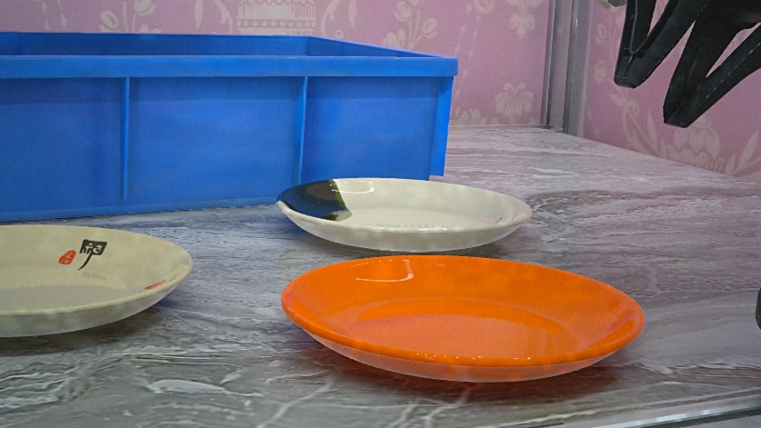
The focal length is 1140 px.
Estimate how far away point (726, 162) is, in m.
1.04
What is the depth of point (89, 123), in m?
0.68
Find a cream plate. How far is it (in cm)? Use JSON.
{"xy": [83, 279], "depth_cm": 53.7}
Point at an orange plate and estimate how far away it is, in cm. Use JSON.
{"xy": [525, 338], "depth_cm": 47.6}
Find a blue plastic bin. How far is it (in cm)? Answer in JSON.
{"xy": [52, 99], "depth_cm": 66.6}
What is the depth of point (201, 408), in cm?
39.9
